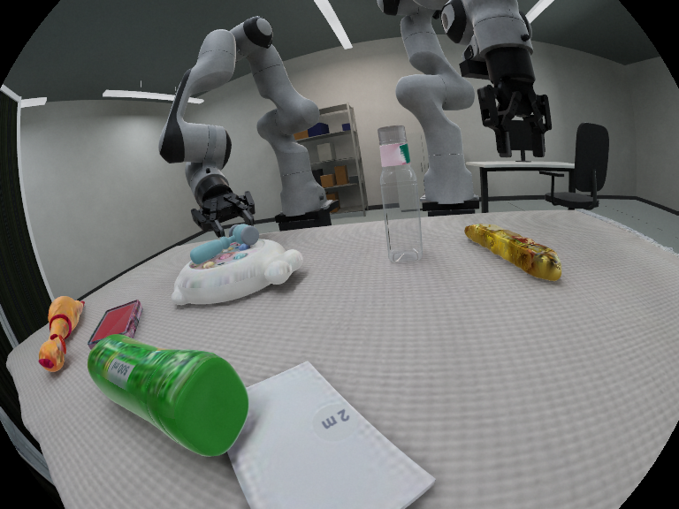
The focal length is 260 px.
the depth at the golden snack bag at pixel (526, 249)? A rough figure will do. 11 inches
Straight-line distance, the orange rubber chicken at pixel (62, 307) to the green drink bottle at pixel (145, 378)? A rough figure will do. 17 inches
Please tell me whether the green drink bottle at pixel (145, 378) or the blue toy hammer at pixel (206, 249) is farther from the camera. The blue toy hammer
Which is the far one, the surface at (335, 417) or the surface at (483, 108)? The surface at (483, 108)
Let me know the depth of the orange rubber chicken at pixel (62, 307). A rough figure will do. 11 inches
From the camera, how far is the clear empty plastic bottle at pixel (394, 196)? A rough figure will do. 14 inches
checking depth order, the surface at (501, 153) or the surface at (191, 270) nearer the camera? The surface at (501, 153)
